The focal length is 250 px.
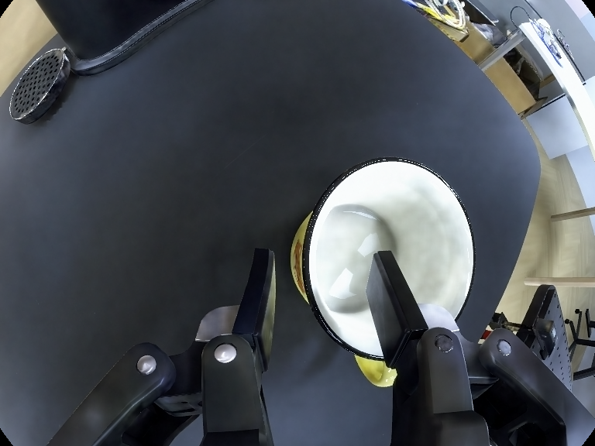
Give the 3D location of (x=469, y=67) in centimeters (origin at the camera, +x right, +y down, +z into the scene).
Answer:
(25.5, -22.9, 25.5)

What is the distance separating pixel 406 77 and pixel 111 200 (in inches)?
12.34

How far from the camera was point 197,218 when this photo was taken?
0.570 feet

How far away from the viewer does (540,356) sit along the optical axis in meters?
0.20

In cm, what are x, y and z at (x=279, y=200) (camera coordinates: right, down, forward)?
(-1.4, -1.7, 18.5)

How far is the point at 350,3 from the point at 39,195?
0.42 metres

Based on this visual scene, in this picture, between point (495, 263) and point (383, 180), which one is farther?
point (495, 263)

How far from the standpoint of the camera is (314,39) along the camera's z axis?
8.39 inches

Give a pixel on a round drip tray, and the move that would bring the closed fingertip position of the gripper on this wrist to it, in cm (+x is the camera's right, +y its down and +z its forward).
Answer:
(53, 86), offset (-24.6, -15.1, 3.6)

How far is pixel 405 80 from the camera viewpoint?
22.4 centimetres

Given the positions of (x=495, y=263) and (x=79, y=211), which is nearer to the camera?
(x=79, y=211)

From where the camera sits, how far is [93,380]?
0.14m

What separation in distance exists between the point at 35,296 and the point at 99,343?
0.09 meters

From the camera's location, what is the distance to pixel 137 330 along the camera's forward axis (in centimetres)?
15.4

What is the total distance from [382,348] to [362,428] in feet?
0.59

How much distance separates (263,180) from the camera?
18.5 cm

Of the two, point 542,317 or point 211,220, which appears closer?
point 211,220

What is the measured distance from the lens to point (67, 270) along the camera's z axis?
14.8 cm
